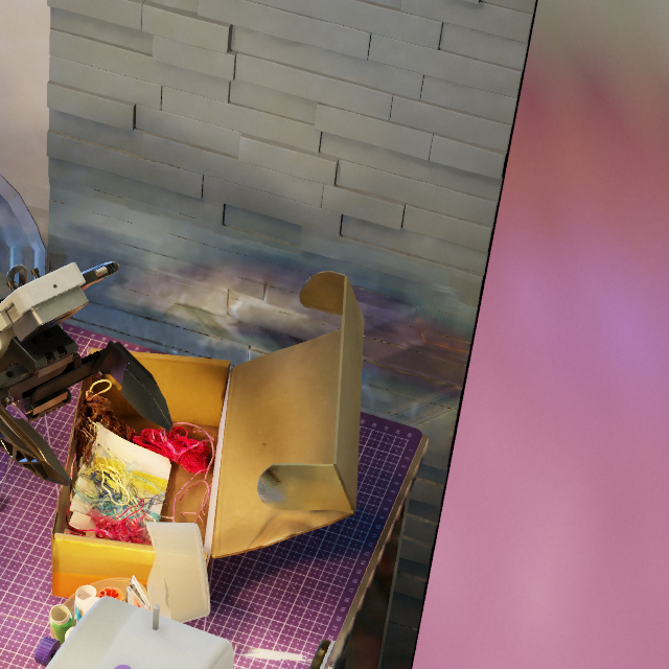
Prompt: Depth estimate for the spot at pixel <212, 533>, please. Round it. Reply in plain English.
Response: 1.5 meters.

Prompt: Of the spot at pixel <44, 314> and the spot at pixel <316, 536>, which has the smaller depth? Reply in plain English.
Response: It looks like the spot at pixel <44, 314> is nearer.

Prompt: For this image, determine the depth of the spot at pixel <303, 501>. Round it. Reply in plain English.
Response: Around 1.5 meters.

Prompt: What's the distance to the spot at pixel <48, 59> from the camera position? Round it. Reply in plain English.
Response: Maybe 1.8 meters.

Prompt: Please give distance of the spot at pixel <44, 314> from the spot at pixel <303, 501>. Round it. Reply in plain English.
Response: Roughly 0.2 meters in a straight line.

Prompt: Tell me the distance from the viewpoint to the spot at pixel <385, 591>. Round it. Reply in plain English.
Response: Looks like 1.8 meters.

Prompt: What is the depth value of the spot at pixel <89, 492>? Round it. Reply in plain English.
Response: Depth: 1.6 meters.

